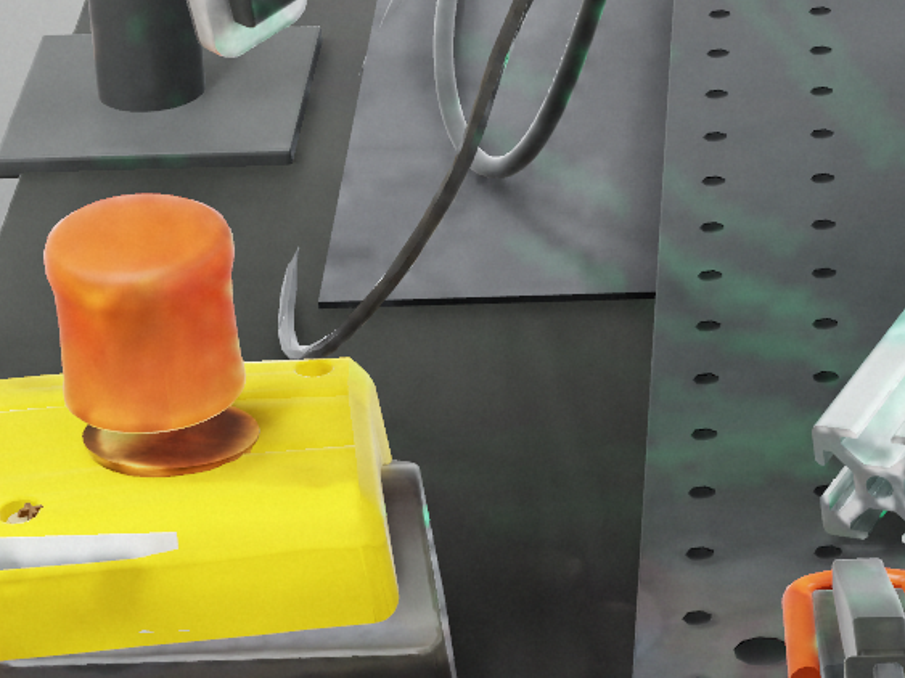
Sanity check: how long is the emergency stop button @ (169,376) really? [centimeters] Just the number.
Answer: 5
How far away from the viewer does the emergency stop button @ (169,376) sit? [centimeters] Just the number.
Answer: 85
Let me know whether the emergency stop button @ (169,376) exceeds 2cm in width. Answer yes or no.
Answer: Yes.
